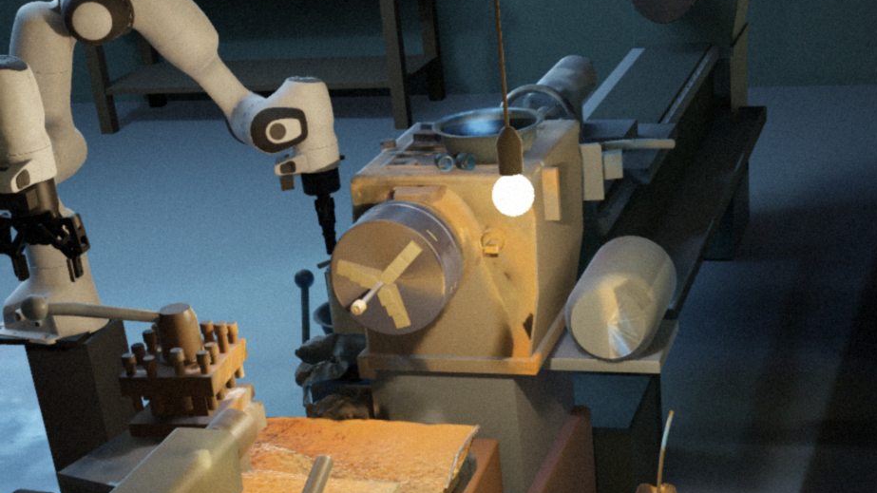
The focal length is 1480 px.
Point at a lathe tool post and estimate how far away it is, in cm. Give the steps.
Position in the image: (187, 392)
Edges: (118, 381), (246, 353)
Apparent size = √((246 − 118)² + (381 − 353)²) = 131 px
Physical size ≈ 19.0 cm
Depth = focal length × physical size / apparent size = 1480 × 19.0 / 131 = 214.7 cm
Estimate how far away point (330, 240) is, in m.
2.964
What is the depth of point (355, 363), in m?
2.941
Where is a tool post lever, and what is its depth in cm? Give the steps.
Position in the image: (35, 304)
Edges: (21, 307), (139, 309)
Apparent size = √((139 − 21)² + (309 − 307)²) = 118 px
Physical size ≈ 16.1 cm
Depth = focal length × physical size / apparent size = 1480 × 16.1 / 118 = 201.9 cm
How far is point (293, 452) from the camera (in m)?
2.282
